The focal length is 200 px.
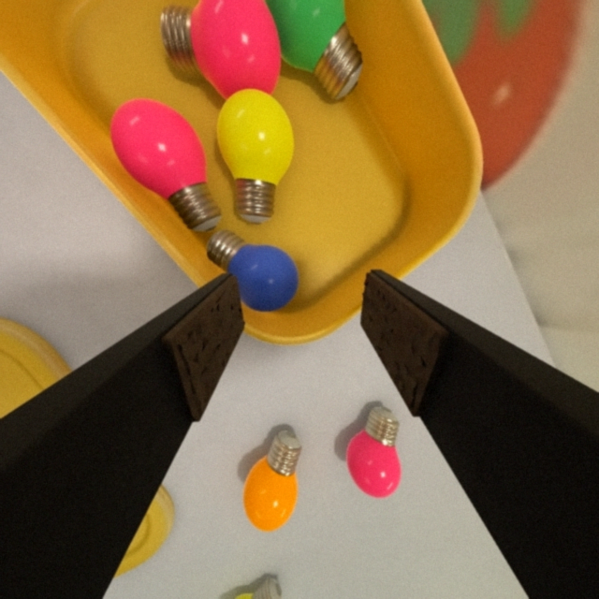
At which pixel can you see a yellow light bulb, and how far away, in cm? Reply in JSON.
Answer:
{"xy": [254, 111], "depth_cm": 9.4}

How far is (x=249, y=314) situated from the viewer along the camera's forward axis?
0.401ft

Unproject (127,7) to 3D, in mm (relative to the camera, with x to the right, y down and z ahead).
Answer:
(-101, -171, 115)

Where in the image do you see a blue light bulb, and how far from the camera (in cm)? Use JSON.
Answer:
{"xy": [279, 284], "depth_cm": 11.0}

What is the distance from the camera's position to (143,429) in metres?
0.034

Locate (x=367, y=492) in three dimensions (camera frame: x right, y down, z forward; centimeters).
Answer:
(5.2, 14.9, 15.1)

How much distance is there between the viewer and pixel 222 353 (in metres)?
0.062

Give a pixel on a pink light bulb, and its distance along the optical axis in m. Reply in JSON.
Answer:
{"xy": [152, 142], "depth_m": 0.092}

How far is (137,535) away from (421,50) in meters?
0.391

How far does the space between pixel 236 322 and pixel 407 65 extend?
0.162 meters

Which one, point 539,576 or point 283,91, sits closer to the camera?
point 539,576

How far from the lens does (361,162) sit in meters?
0.145

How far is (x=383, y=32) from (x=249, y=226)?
0.419ft

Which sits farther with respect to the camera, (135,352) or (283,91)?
(283,91)

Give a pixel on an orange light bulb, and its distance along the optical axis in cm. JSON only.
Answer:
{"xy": [261, 507], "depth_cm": 13.8}

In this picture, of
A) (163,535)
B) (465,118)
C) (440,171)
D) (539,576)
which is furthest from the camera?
(163,535)

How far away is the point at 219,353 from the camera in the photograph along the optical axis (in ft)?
0.197

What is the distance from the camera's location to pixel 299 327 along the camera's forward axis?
12.5 cm

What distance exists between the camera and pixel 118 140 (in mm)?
92

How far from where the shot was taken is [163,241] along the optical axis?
9.1 cm

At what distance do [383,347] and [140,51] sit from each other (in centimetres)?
21.5
